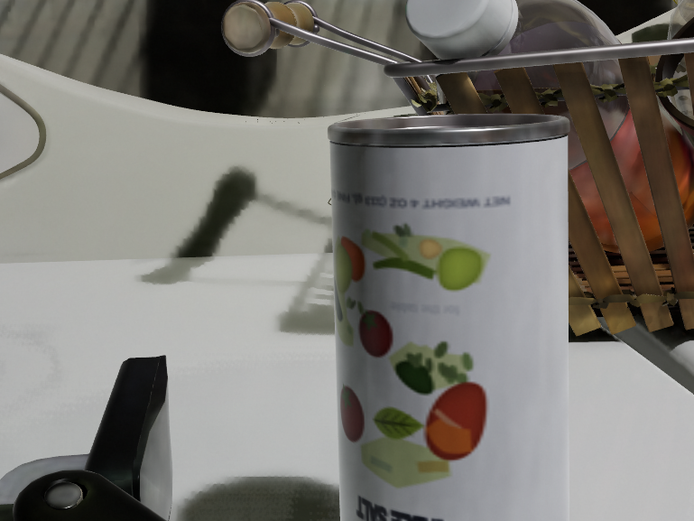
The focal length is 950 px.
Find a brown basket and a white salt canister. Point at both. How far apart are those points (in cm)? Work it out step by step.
Brown basket: pixel (279, 27), depth ≈ 39.1 cm
White salt canister: pixel (418, 400), depth ≈ 15.5 cm
Difference in the image plane ≈ 9.8 cm
Depth difference = 39.1 - 15.5 = 23.6 cm
Distance = √(difference in the image plane² + depth difference²) = √(9.8² + 23.6²) = 25.6 cm
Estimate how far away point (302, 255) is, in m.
0.543
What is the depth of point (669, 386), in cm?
29.5
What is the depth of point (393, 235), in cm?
15.4
